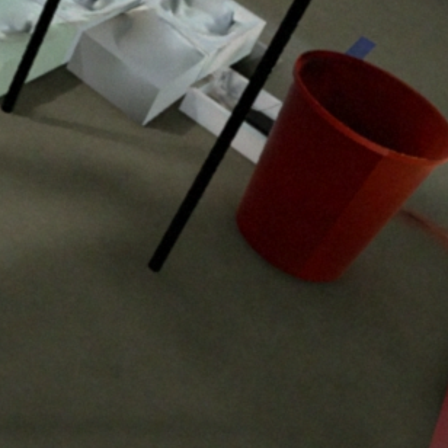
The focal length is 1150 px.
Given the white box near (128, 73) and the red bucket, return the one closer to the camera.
the red bucket
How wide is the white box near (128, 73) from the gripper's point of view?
roughly 0.26 meters
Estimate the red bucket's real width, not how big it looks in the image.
roughly 0.29 meters
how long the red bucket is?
roughly 0.45 meters
